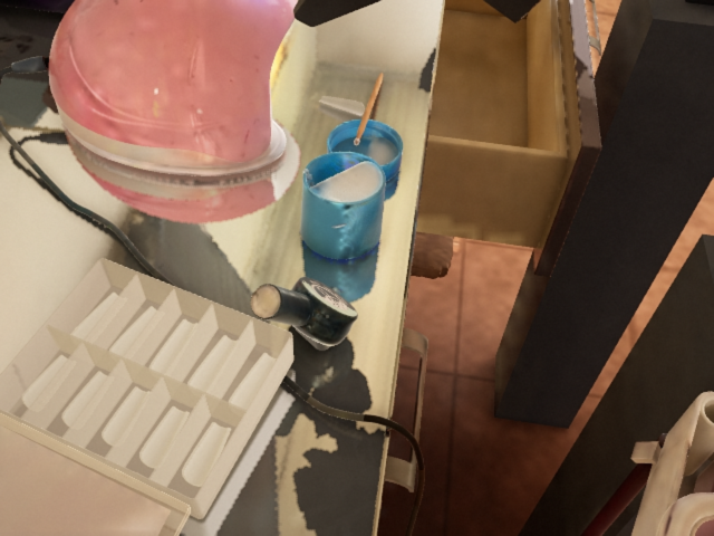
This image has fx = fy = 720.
The wooden manicure stick at [378, 85] is how far from the camera? In centimetres, please. Looks like 60.9 cm.
How much distance separates the camera from the blue gel jar at [348, 213]? In centimetres, please. About 46.2 cm.
Quick one: the black nail polish bottle at [335, 312] nearer the lens than the spot at [454, 340]? Yes.
